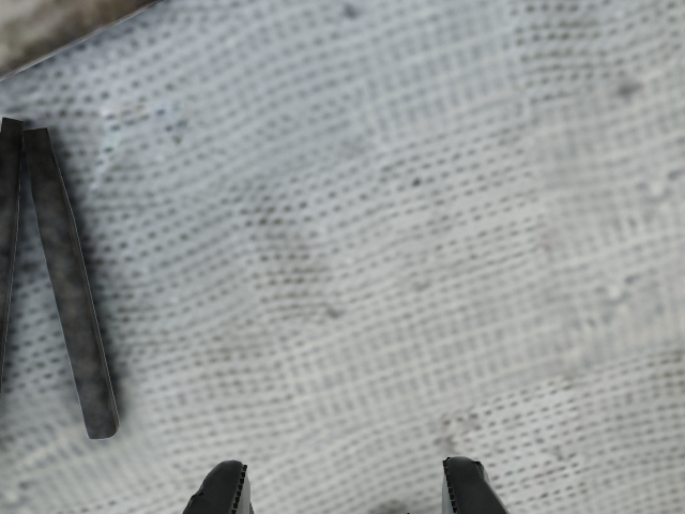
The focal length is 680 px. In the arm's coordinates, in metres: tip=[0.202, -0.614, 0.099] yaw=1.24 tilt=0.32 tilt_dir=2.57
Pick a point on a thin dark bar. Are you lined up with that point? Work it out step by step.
Thin dark bar: at (96, 389)
Spot straight below the gripper: (319, 258)
Offset right in the picture ~ -0.069 m
Offset up in the picture ~ -0.034 m
Picture right, in the arm's axes = (cos(yaw), sin(yaw)) = (cos(1.24), sin(1.24)) = (0.325, 0.946)
Picture up, in the arm's axes = (-sin(yaw), cos(yaw)) = (-0.946, 0.325)
Move = offset right * picture right + offset up * picture up = -0.069 * (0.325, 0.946) + (-0.034) * (-0.946, 0.325) = (0.010, -0.076) m
Goal = tip + move = (0.202, -0.614) + (0.010, -0.076) = (0.212, -0.690) m
Length of the move = sqrt(0.010**2 + (-0.076)**2) = 0.077 m
Lined up (within 0.02 m)? 0.077 >= 0.02, so no
